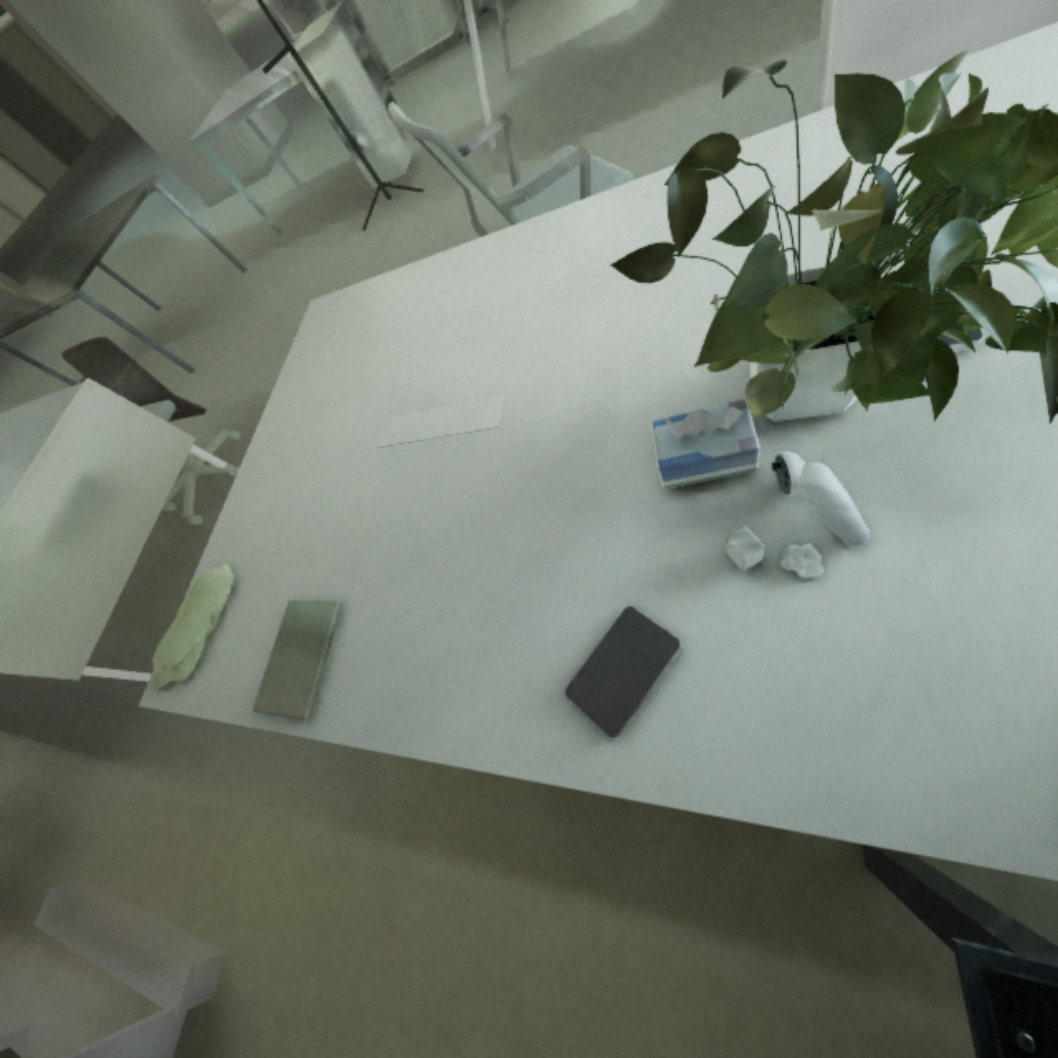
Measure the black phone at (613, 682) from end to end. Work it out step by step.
True span: about 14.3 cm
Endpoints: (588, 717), (656, 623)
Span in the image = sqrt((656 - 588)^2 + (717 - 623)^2) = 116 px
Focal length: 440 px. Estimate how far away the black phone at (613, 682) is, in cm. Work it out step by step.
Depth = focal length * true span / span in the image = 440 * 14.3 / 116 = 54.2 cm
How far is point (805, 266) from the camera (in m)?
0.695
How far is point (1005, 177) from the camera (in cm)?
34.8
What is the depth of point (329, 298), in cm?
130.4
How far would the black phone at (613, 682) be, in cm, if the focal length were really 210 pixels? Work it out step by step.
Depth = focal length * true span / span in the image = 210 * 14.3 / 116 = 25.9 cm
